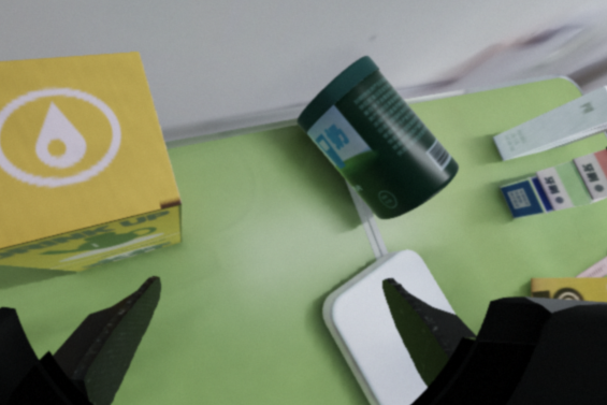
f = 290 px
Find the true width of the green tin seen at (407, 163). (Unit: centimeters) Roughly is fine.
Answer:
About 13 cm across.
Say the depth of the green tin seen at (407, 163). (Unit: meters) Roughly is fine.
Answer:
Looks like 0.29 m.
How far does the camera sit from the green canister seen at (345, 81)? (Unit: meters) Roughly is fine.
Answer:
0.29 m from the camera.
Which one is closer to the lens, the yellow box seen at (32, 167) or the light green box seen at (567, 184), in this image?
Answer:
The yellow box.
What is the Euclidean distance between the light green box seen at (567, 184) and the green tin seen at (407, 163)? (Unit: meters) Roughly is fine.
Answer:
My estimate is 0.28 m.
